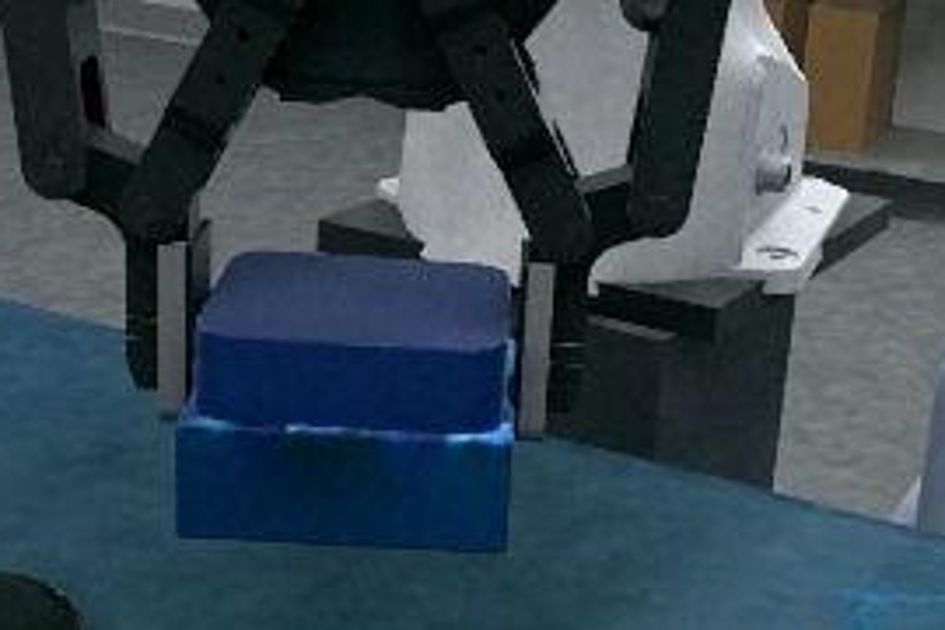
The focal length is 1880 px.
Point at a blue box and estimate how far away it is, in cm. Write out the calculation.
Pixel: (372, 407)
Endpoints: (193, 393), (510, 408)
Size in pixels = sqrt((510 - 193)**2 + (408 - 393)**2) = 317 px
Actual size ~ 6.0 cm
Distance = focal length * actual size / size in pixels = 1880 * 6.0 / 317 = 35.6 cm
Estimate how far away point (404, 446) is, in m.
0.355
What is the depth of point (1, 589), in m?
0.431
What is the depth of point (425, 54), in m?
0.351
